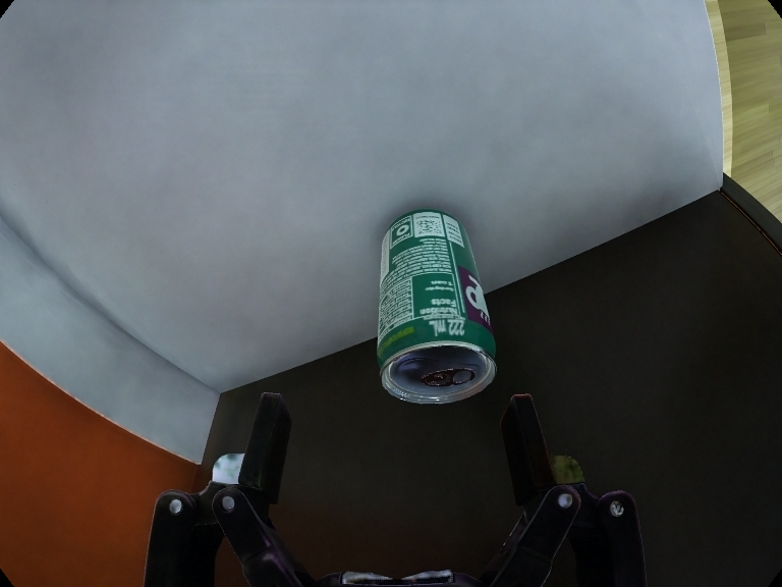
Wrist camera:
Q1. hand lined up w/ the spot at pixel (315,321) to within 2 inches?
A1. No

Q2. How far across, left or right, is the spot at pixel (185,443) from the jaws?
A2. Left: 10 inches

Q3. Would moving the gripper 6 inches in its pointing direction leave it still before the green soda can at (424,245)?
A3. No

Q4. From the tips of the fingers, how far forward along the approach axis is the spot at pixel (185,443)?
A4. 2 inches

Q5. Along the approach direction, how far is the spot at pixel (311,336) past the fingertips?
A5. 5 inches

Q6. Measured only along the gripper's pointing direction, how far away from the fingertips is the spot at pixel (315,321)?
A6. 5 inches

Q7. Tell me the sideways offset of the spot at pixel (311,336) relative to the end effector.
A7. Left: 3 inches

